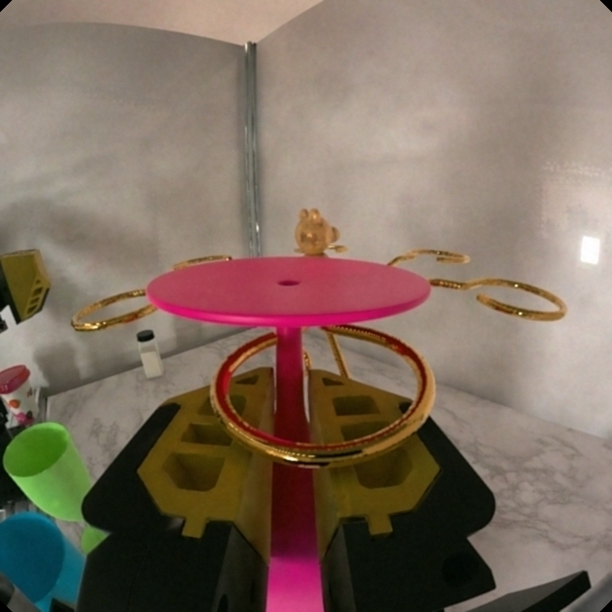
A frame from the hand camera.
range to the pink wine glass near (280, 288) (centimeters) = 7
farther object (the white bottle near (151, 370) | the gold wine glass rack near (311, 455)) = white bottle
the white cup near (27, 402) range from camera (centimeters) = 39
